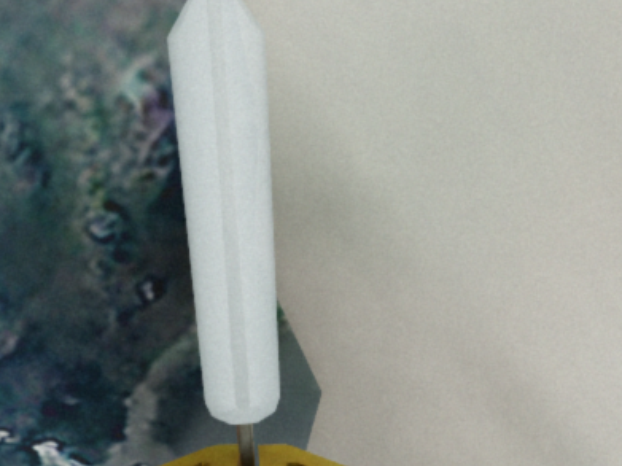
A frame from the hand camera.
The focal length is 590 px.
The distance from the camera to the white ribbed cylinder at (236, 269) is 0.07 metres.
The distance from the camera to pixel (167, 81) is 0.10 metres.
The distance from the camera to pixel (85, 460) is 0.14 metres.
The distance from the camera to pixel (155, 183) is 0.11 metres.
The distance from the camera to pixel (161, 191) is 0.11 metres.
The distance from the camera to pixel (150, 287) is 0.12 metres.
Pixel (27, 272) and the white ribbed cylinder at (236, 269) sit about 0.07 metres from each other.
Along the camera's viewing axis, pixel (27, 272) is 0.12 metres out.
